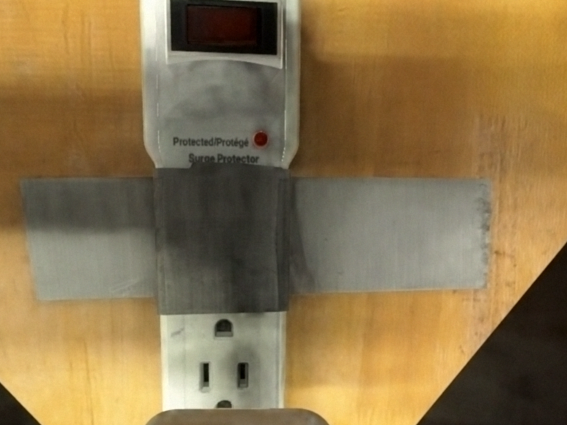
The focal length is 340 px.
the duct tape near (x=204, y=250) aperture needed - 4.8 centimeters
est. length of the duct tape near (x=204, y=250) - 18.9 centimeters
